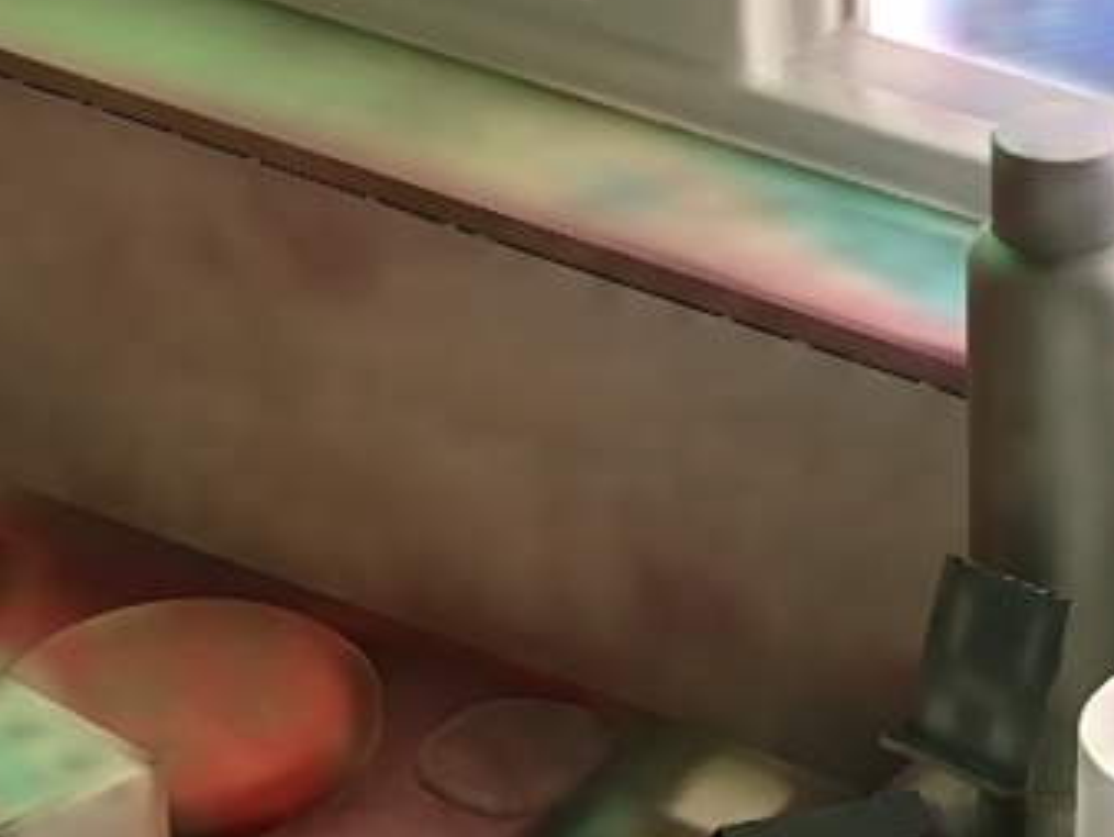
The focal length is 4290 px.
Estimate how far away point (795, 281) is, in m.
1.794
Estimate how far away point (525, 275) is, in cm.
184.6
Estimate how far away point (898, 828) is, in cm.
105.3
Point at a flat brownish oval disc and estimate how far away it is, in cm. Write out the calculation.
Position in the image: (476, 762)
Edges: (435, 794), (594, 715)
Apparent size = √((594 − 435)² + (794 − 715)²) = 178 px
True size ≈ 8.0 cm
Depth = focal length × true size / apparent size = 4290 × 8.0 / 178 = 192.8 cm
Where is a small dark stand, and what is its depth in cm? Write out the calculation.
Position in the image: (993, 614)
Edges: (880, 740), (1041, 742)
Apparent size = √((1041 − 880)² + (742 − 740)²) = 161 px
True size ≈ 6.3 cm
Depth = focal length × true size / apparent size = 4290 × 6.3 / 161 = 167.9 cm
